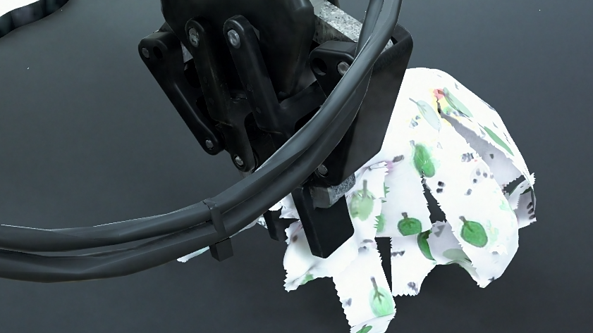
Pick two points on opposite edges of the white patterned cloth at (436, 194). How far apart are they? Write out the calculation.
Actual size ≈ 13.1 cm
Endpoints: (346, 314), (498, 114)
Size in the image = √((498 − 346)² + (314 − 114)²) = 251 px
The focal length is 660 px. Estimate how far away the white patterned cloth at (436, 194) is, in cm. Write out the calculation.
Depth = focal length × actual size ÷ size in the image = 660 × 13.1 ÷ 251 = 34.4 cm
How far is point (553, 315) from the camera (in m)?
0.412
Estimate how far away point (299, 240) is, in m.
0.306
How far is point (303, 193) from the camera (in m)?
0.267
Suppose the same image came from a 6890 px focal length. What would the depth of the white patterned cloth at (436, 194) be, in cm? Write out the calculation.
Depth = focal length × actual size ÷ size in the image = 6890 × 13.1 ÷ 251 = 359.6 cm
